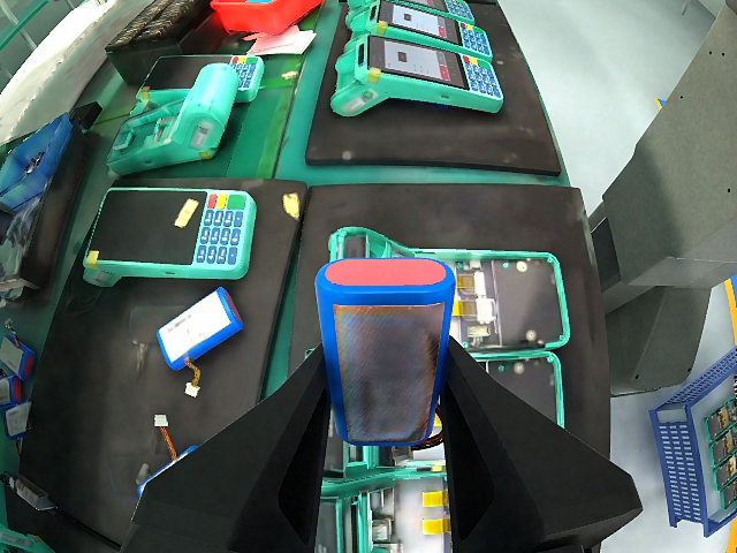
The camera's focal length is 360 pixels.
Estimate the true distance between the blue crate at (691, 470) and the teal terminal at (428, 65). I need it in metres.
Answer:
Best guess: 1.06 metres.
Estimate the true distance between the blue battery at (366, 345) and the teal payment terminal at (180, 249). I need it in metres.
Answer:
Best guess: 0.22 metres.
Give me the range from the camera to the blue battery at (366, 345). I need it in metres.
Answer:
0.09 metres from the camera.
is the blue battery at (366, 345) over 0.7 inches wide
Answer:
Yes
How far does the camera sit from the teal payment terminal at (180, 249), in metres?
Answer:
0.25 metres.
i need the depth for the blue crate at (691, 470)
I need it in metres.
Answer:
Roughly 0.54 metres.
